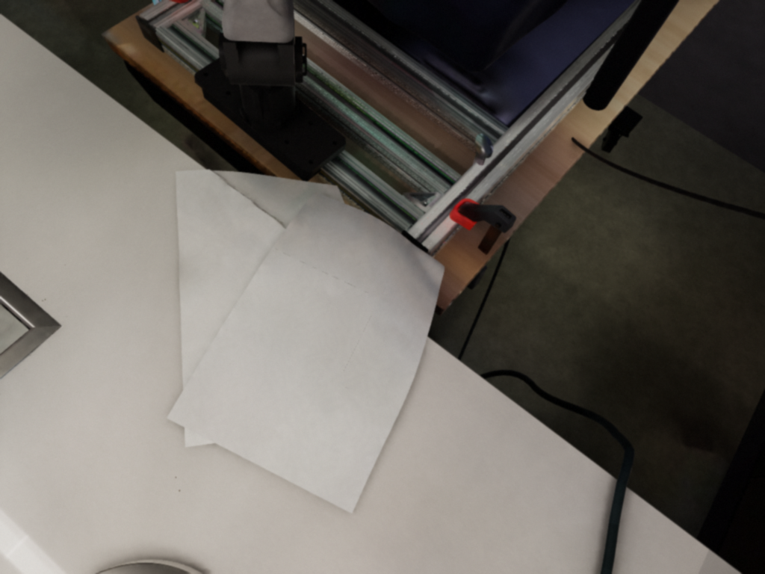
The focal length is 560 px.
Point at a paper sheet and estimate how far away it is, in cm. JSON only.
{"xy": [290, 418], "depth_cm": 48.6}
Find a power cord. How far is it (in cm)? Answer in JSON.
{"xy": [629, 458], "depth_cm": 50.2}
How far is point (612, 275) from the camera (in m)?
1.594
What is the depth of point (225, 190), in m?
0.573
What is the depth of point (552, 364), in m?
1.463
